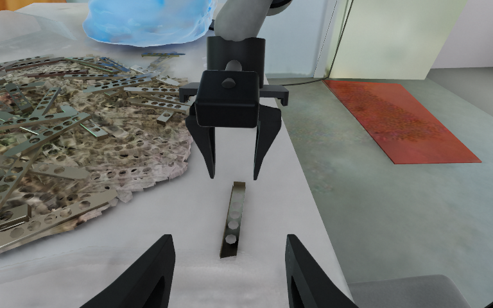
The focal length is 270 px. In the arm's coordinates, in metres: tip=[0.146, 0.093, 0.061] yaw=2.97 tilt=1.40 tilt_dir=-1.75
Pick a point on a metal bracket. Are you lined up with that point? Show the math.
Metal bracket: pixel (233, 249)
Going straight down, the gripper lands: below the image
Error right in the image ≈ -0.004 m
Error up in the image ≈ 0.092 m
Image right, in the arm's axes = (cos(yaw), sin(yaw)) = (cos(2.97), sin(2.97)) = (-0.985, 0.171)
Image up, in the arm's axes = (-sin(yaw), cos(yaw)) = (-0.171, -0.985)
Move = error right · image right + error up · image up = -0.004 · (-0.985, 0.171) + 0.092 · (-0.171, -0.985) = (-0.012, -0.091) m
Target = tip + move = (0.146, 0.093) + (-0.012, -0.091) = (0.134, 0.002) m
Length of the move = √((-0.012)² + (-0.091)²) = 0.092 m
Lined up (within 0.02 m)? 0.092 ≥ 0.02, so no
